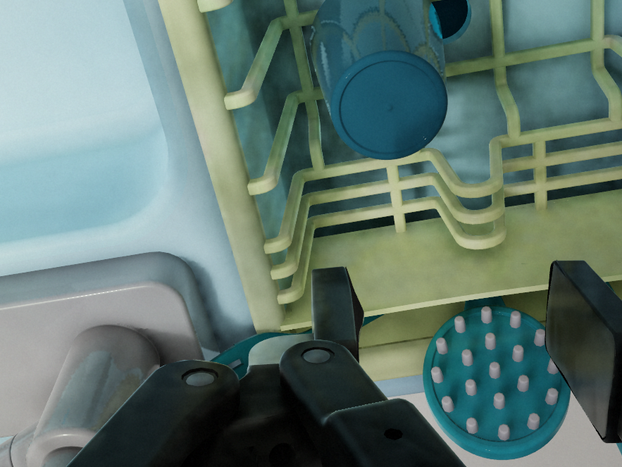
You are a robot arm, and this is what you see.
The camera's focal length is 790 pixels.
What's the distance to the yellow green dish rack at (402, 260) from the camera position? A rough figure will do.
Around 25 centimeters
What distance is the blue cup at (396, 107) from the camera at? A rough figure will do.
Around 20 centimeters
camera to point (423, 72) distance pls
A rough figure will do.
Around 20 centimeters
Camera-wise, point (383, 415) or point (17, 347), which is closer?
Point (383, 415)
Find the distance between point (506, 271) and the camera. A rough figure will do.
Around 23 centimeters
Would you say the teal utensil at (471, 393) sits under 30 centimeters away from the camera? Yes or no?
Yes
